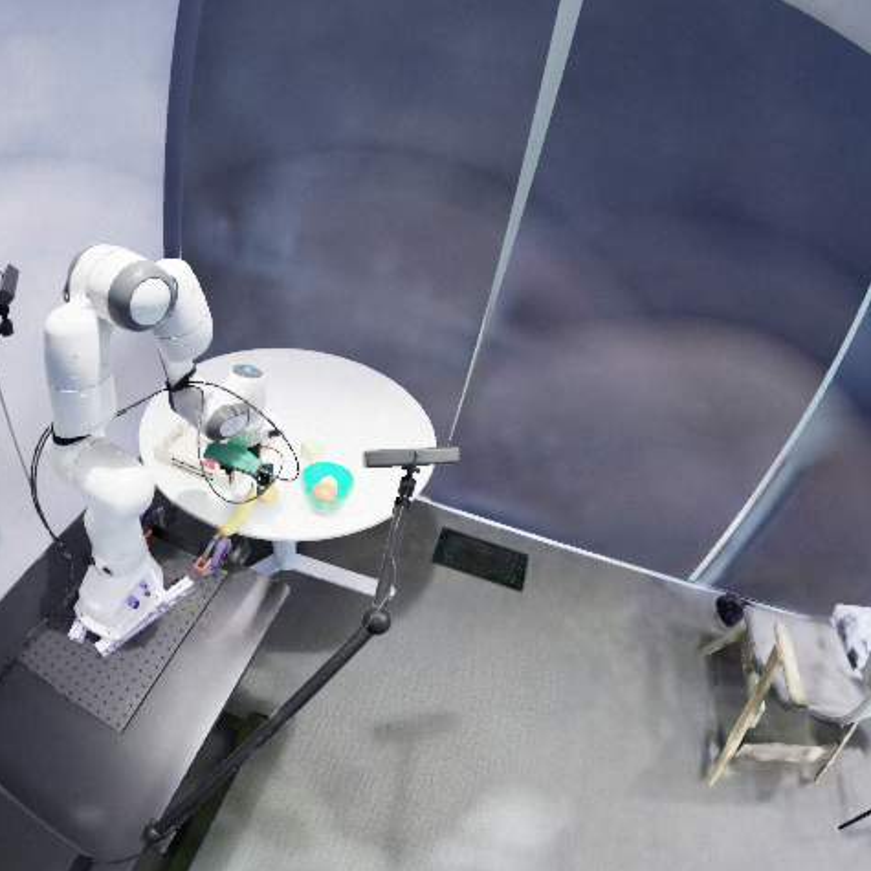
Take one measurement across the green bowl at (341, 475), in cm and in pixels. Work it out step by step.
Real size ≈ 14.9 cm
Edges: (300, 486), (353, 486)
Size in the image = 353 - 300 = 53 px
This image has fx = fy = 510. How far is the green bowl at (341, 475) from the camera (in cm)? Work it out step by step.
Depth = focal length * real size / size in the image = 510 * 14.9 / 53 = 143.4 cm
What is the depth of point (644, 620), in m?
2.148
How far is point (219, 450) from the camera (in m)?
1.066
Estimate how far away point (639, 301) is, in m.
1.717
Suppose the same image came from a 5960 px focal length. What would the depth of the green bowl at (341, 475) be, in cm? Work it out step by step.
Depth = focal length * real size / size in the image = 5960 * 14.9 / 53 = 1675.5 cm
